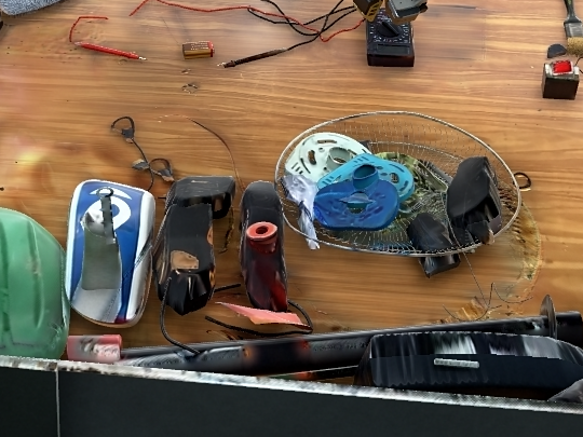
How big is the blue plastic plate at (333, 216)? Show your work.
Physical span ≈ 12.9 cm
Opposite edges: (313, 205), (399, 205)
Span in pixels = 399 - 313 = 86 px
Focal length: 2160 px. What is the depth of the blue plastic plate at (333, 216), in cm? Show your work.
Depth = focal length × physical span / span in pixels = 2160 × 12.9 / 86 = 324.0 cm
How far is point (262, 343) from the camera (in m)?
2.89
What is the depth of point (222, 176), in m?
3.15
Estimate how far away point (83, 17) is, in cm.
342.9
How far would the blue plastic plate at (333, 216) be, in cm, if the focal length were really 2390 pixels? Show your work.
Depth = focal length × physical span / span in pixels = 2390 × 12.9 / 86 = 358.5 cm
